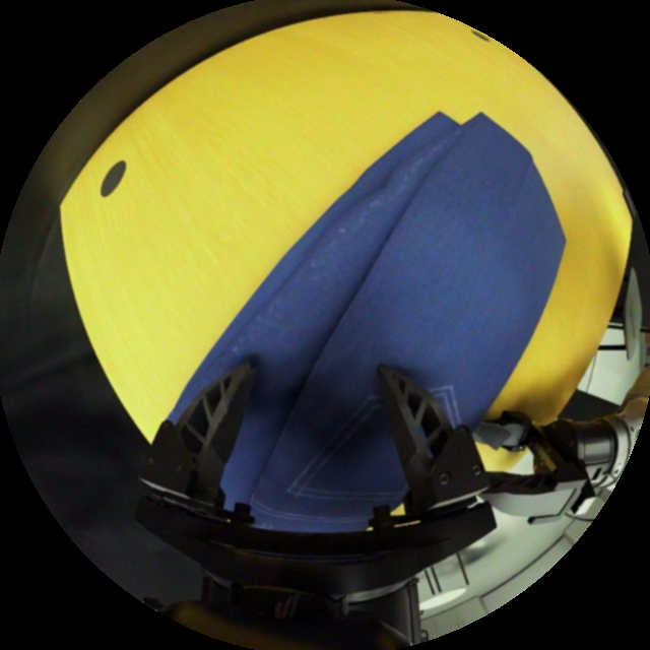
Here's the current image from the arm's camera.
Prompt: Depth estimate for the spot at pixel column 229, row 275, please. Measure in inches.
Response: 7.1 in

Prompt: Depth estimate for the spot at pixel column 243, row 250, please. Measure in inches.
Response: 7.0 in

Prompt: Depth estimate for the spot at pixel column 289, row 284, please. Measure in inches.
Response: 6.1 in

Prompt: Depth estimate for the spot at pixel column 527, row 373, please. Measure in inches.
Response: 7.2 in

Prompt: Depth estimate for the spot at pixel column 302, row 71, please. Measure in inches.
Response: 6.3 in

